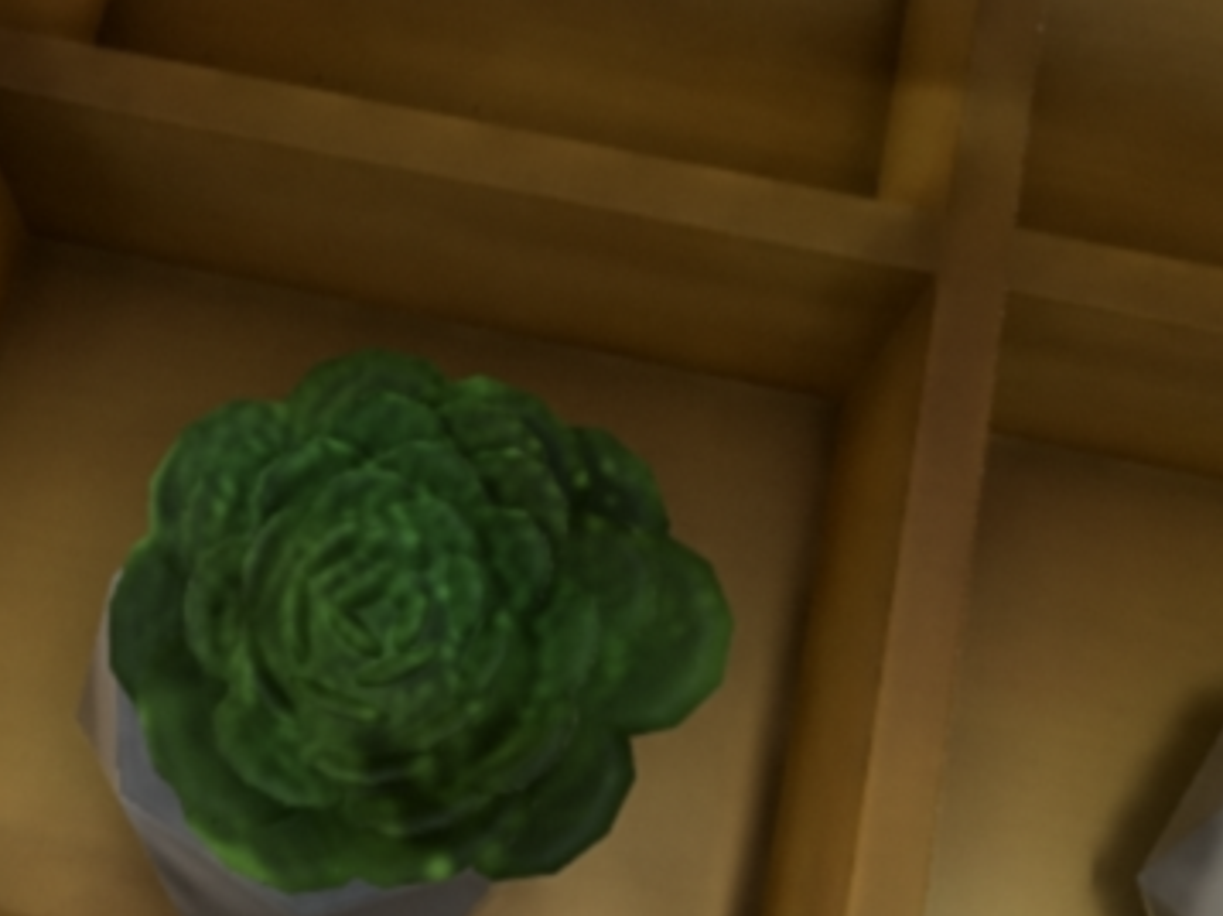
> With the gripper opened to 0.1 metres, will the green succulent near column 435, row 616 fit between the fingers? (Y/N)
Y
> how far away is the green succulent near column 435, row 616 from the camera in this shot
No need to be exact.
approx. 0.18 metres
